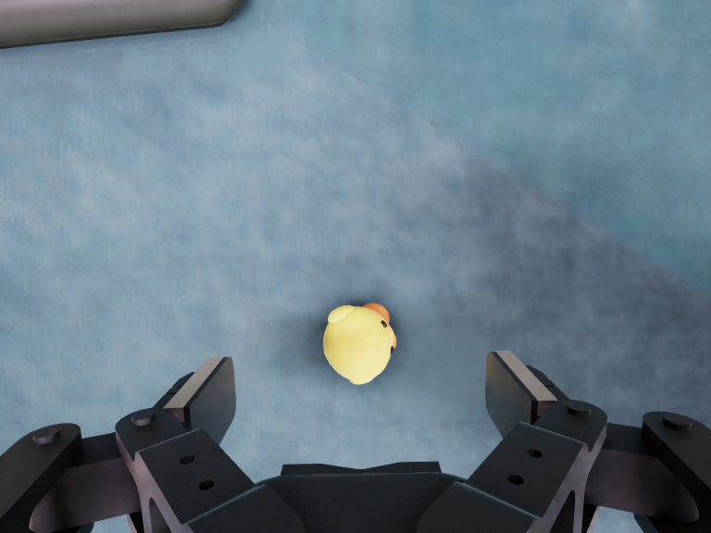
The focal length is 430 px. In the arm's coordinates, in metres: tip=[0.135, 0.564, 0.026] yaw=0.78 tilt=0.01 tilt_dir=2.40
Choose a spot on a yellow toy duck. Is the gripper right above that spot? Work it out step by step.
Yellow toy duck: pixel (351, 328)
Going straight down, the gripper lands at: (359, 351)
Gap right in the picture ≈ -0.003 m
Gap up in the picture ≈ 0.007 m
Picture right, in the arm's axes = (cos(yaw), sin(yaw)) = (cos(0.78), sin(0.78)) = (0.711, 0.703)
Picture up, in the arm's axes = (-sin(yaw), cos(yaw)) = (-0.703, 0.711)
Move = gap right * picture right + gap up * picture up = -0.003 * (0.711, 0.703) + 0.007 * (-0.703, 0.711) = (-0.007, 0.003) m
New position = tip + move = (0.135, 0.564) + (-0.007, 0.003) = (0.128, 0.567) m
Length of the move = sqrt((-0.007)^2 + 0.003^2) = 0.008 m
Lined up (within 0.02 m)? 0.008 < 0.02, so yes
